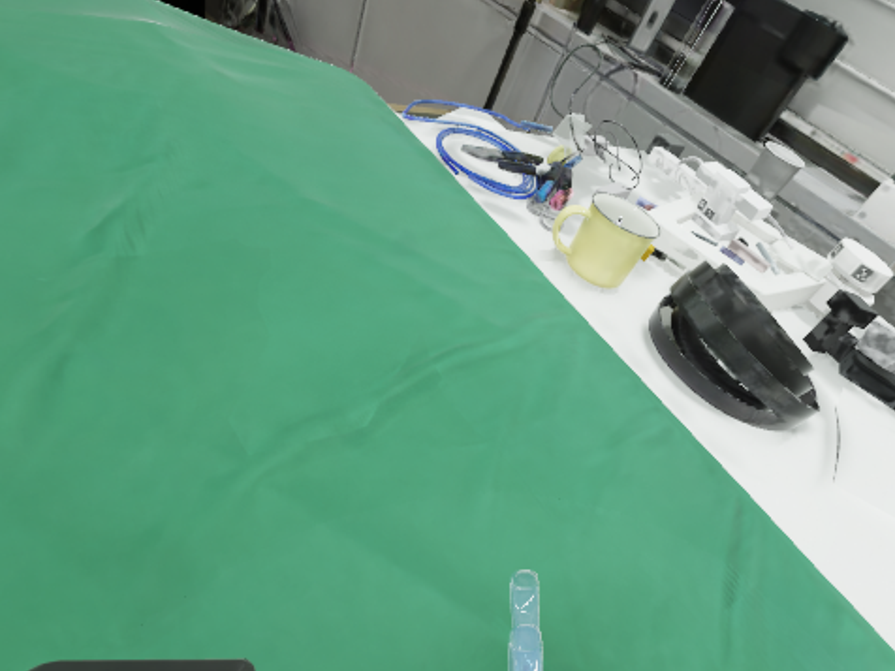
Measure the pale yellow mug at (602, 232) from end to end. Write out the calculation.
Actual span ≈ 12.0 cm
Edge pixels: (573, 271), (627, 200)
Span in the image = √((627 − 573)² + (271 − 200)²) = 89 px
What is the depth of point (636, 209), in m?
0.735
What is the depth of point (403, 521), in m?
0.353
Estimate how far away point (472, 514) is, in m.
0.377
